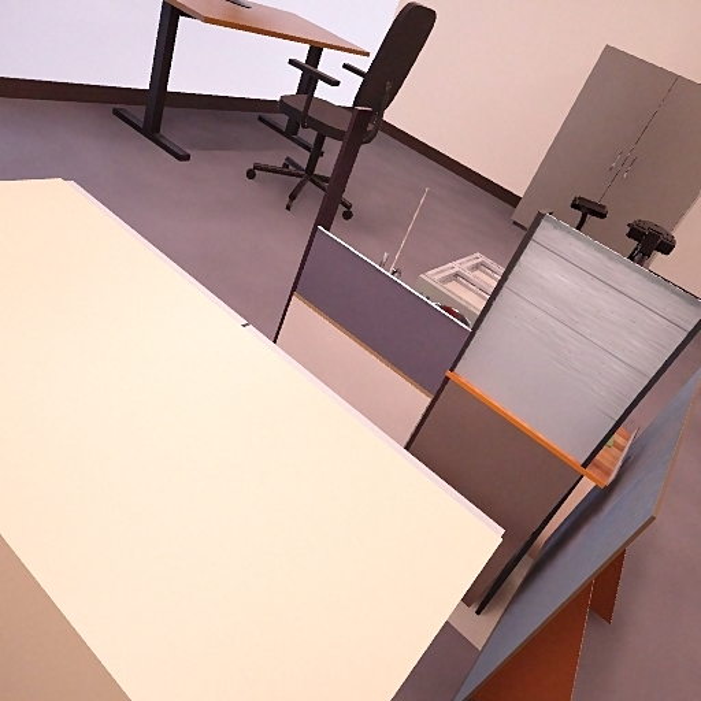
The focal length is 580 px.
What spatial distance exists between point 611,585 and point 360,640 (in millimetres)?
1277

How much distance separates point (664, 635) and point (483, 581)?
62.6cm

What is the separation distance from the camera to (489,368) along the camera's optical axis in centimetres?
123.1

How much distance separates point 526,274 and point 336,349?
515 millimetres

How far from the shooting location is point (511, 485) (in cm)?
126.6

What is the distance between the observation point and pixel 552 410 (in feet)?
3.853

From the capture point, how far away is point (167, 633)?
1.463ft

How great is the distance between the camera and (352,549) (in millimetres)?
570

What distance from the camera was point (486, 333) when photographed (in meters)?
1.212

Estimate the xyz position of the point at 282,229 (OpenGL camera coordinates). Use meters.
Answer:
(-0.329, 0.589, -2.812)

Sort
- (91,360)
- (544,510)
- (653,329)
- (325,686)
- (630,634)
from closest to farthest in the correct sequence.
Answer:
(325,686) < (91,360) < (653,329) < (544,510) < (630,634)

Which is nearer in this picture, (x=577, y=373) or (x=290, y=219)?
(x=577, y=373)

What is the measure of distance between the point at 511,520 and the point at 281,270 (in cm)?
153.5

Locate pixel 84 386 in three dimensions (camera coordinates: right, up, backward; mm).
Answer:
(-283, -39, -615)

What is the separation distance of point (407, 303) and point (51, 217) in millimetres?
721

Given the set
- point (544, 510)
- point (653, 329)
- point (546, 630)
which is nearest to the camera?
point (653, 329)

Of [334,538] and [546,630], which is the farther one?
[546,630]

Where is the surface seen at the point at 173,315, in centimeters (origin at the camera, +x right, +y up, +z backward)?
(-23.6, 4.6, -76.9)

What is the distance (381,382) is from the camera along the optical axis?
139.2 cm

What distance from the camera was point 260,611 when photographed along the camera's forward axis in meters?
0.486

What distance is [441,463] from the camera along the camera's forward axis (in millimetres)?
1357

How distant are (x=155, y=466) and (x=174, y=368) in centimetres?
15.3
